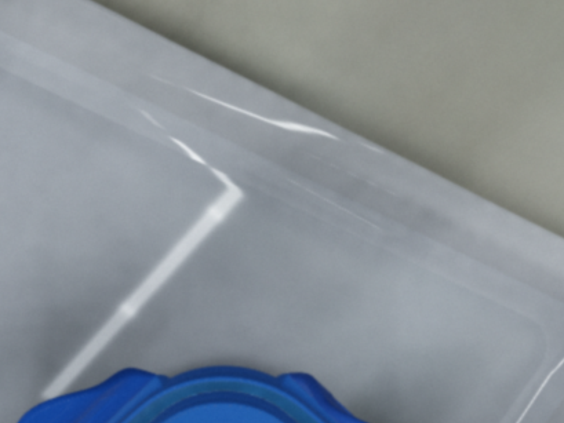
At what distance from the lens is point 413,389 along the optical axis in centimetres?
10.4

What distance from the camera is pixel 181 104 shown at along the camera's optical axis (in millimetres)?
83

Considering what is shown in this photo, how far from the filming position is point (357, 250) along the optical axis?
9.8 cm

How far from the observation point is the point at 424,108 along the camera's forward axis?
3.91 inches

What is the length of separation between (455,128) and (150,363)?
0.100 m

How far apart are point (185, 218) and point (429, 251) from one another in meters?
0.063

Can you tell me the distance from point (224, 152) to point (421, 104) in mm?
50

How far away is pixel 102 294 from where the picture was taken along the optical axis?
0.299 feet

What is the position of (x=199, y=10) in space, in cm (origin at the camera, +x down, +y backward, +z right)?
(-4.6, -9.0, -2.0)

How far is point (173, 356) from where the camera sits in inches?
3.74

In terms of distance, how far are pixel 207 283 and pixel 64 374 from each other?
49 millimetres

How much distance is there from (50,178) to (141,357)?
5.3 centimetres

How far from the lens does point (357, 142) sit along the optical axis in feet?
0.281

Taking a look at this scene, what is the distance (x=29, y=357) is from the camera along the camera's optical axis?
0.090m

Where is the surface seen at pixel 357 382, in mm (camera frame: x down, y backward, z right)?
(49, -102, 21)

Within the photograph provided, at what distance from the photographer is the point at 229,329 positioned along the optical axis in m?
0.096

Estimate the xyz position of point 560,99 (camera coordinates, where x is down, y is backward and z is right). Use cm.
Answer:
(-2.6, -10.3, 6.7)

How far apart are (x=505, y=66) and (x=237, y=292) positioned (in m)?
0.086
